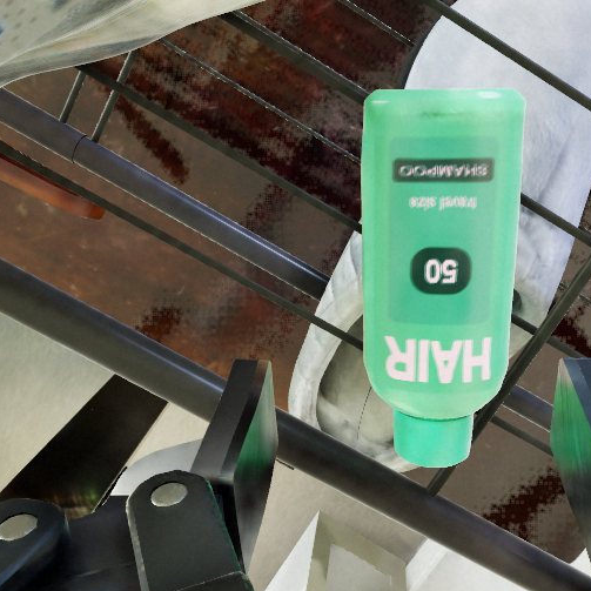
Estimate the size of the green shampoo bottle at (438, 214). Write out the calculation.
Real span ~ 8.1 cm
Edges: (426, 418), (446, 89)
Span in pixels = sqrt((446 - 426)**2 + (418 - 89)**2) = 330 px
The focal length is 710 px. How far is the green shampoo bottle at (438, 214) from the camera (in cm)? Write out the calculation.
Depth = focal length * real span / span in pixels = 710 * 8.1 / 330 = 17.4 cm
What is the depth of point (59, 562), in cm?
9.6
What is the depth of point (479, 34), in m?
0.180
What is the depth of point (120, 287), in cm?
52.5
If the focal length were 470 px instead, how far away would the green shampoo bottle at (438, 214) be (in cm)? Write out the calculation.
Depth = focal length * real span / span in pixels = 470 * 8.1 / 330 = 11.5 cm
